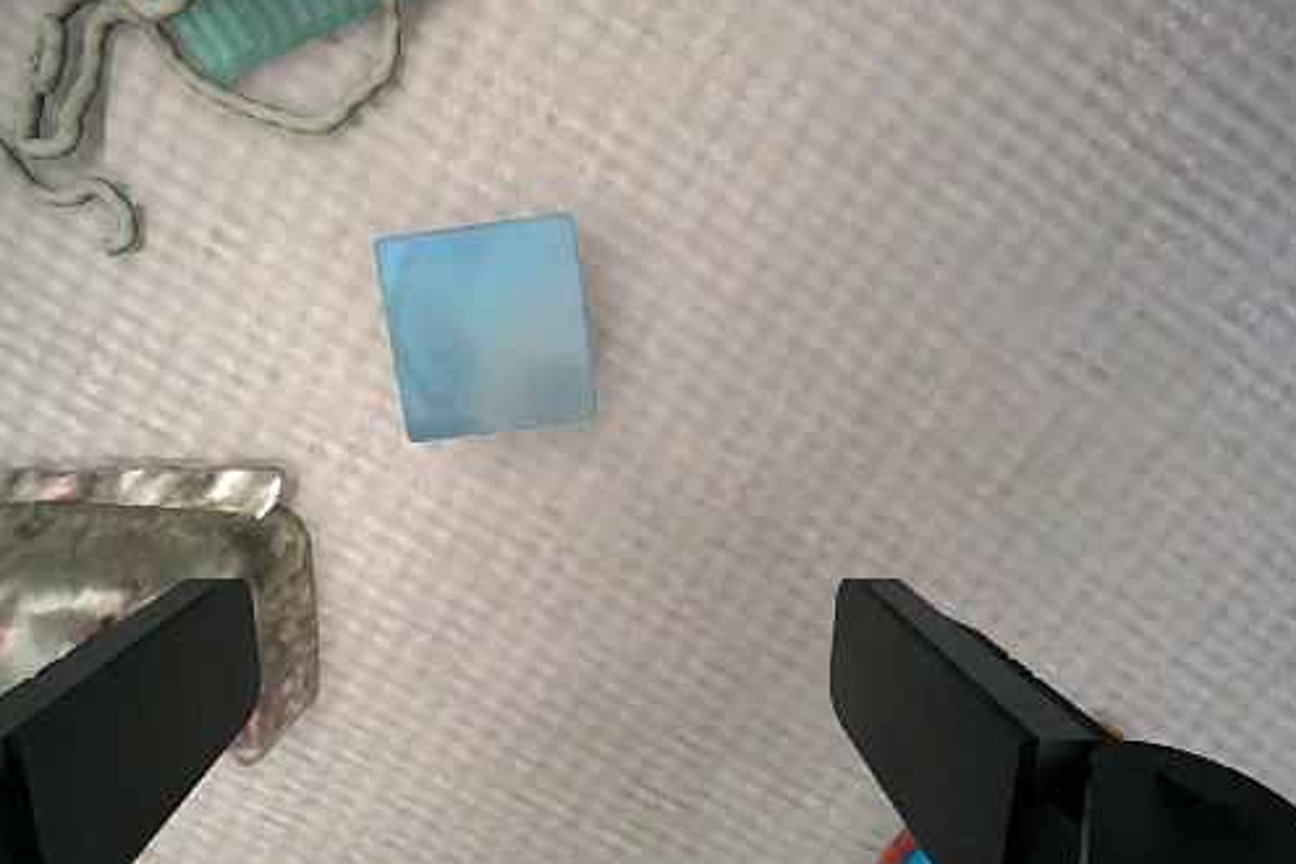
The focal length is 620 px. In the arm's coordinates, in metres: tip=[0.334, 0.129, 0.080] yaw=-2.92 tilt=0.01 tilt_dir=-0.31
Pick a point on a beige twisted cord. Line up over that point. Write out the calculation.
Beige twisted cord: pixel (132, 14)
Spot straight below the gripper: (566, 459)
Error right in the picture ~ -0.125 m
Error up in the picture ~ 0.135 m
Picture right, in the arm's axes = (cos(yaw), sin(yaw)) = (cos(-2.92), sin(-2.92)) = (-0.976, -0.220)
Picture up, in the arm's axes = (-sin(yaw), cos(yaw)) = (0.220, -0.976)
Move = error right * picture right + error up * picture up = -0.125 * (-0.976, -0.220) + 0.135 * (0.220, -0.976) = (0.152, -0.104) m
New position = tip + move = (0.334, 0.129) + (0.152, -0.104) = (0.486, 0.025) m
Length of the move = sqrt(0.152**2 + (-0.104)**2) = 0.184 m
Lined up already (within 0.02 m)? 0.184 >= 0.02, so no
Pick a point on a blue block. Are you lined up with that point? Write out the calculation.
Blue block: pixel (501, 367)
Spot straight below the gripper: (566, 459)
Error right in the picture ~ -0.015 m
Error up in the picture ~ 0.035 m
Picture right, in the arm's axes = (cos(yaw), sin(yaw)) = (cos(-2.92), sin(-2.92)) = (-0.976, -0.220)
Picture up, in the arm's axes = (-sin(yaw), cos(yaw)) = (0.220, -0.976)
Move = error right * picture right + error up * picture up = -0.015 * (-0.976, -0.220) + 0.035 * (0.220, -0.976) = (0.022, -0.031) m
New position = tip + move = (0.334, 0.129) + (0.022, -0.031) = (0.356, 0.098) m
Length of the move = sqrt(0.022**2 + (-0.031)**2) = 0.038 m
Lined up (within 0.02 m)? 0.038 >= 0.02, so no
